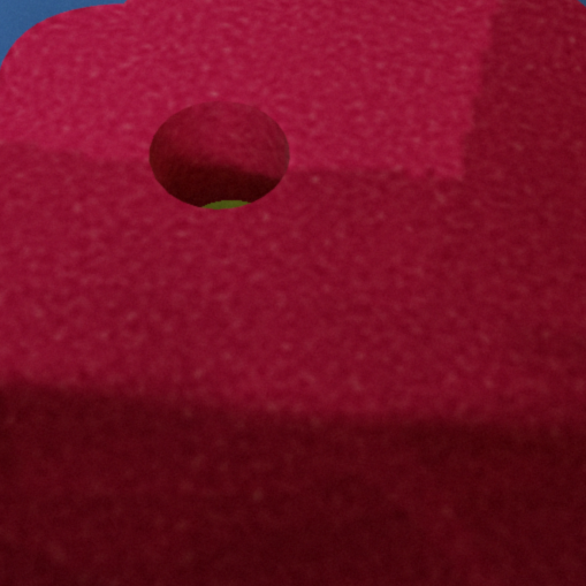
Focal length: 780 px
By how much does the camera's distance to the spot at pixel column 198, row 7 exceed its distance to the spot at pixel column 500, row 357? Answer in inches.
0.9 in.
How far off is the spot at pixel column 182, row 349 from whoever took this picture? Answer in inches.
3.0 in.
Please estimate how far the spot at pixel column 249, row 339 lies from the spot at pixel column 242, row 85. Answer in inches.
1.3 in.
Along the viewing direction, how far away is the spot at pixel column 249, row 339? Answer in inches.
3.0 in.
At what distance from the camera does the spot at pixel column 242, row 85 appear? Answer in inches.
3.6 in.
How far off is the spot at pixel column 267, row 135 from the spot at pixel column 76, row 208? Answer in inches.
1.0 in.
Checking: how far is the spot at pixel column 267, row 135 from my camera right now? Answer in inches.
3.7 in.
